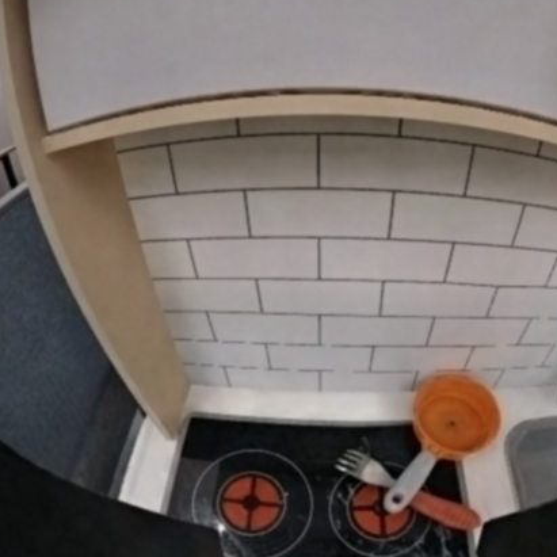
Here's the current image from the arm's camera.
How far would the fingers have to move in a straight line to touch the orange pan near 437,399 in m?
0.296
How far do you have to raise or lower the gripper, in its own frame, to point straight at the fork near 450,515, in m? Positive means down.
0.118
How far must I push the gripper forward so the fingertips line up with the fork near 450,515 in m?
0.160
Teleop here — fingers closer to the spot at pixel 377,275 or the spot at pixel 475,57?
spot at pixel 475,57
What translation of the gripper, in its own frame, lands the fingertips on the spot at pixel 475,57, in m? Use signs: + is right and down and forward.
(0.054, -0.160, 0.044)
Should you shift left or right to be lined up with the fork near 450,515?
right
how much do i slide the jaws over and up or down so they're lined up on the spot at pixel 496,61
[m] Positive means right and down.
(0.064, -0.160)
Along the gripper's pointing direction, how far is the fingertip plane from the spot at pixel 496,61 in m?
0.044
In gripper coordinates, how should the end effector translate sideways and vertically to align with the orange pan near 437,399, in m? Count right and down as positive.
(0.110, 0.049)
